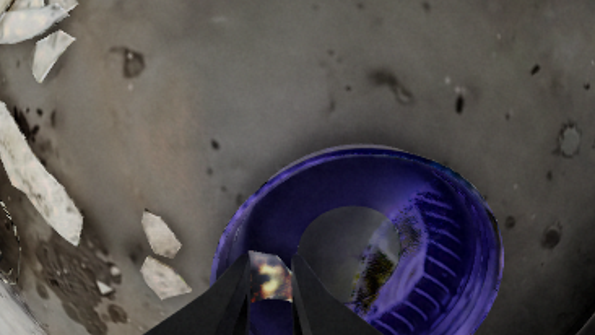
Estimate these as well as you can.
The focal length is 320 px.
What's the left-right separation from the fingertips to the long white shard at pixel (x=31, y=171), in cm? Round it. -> 13 cm to the left
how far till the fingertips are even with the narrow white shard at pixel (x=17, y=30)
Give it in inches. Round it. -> Around 2 in
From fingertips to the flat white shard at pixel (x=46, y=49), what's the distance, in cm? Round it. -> Around 15 cm
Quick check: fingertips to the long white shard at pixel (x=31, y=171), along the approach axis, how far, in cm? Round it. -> Around 4 cm
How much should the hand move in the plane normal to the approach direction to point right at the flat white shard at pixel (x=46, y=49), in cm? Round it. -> 11 cm to the left; 9 cm up
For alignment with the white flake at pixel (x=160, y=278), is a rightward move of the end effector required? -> No
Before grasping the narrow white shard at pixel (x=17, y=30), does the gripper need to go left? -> Yes
